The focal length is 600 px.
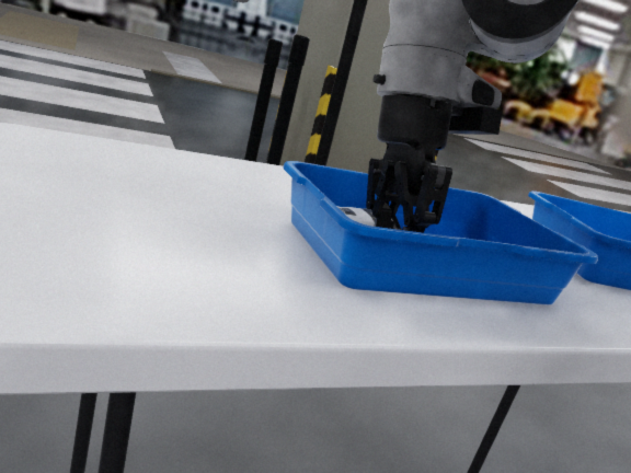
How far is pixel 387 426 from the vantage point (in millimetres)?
1786

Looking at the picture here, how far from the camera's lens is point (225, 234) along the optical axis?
66.7 cm

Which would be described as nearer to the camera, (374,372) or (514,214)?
(374,372)

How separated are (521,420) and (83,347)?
1.870 meters

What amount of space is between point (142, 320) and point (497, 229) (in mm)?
541

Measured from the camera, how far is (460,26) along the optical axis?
1.960 feet

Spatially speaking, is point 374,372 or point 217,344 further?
point 374,372

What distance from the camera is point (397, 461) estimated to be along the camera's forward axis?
1.650 meters

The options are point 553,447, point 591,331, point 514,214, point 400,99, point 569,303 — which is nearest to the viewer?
point 400,99

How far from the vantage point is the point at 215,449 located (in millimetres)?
1531

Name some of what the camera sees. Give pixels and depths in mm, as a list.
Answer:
- blue bin [493,231]: 836 mm

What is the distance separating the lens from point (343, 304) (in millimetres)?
564

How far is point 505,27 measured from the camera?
504mm

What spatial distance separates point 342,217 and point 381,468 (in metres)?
1.230

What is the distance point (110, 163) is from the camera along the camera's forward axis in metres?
0.821

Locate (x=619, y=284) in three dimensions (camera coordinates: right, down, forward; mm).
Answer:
(428, 67, 834)

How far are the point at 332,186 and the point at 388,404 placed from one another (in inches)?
50.29

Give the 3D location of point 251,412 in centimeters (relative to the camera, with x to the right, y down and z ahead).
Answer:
(-17.9, 49.3, 170.1)
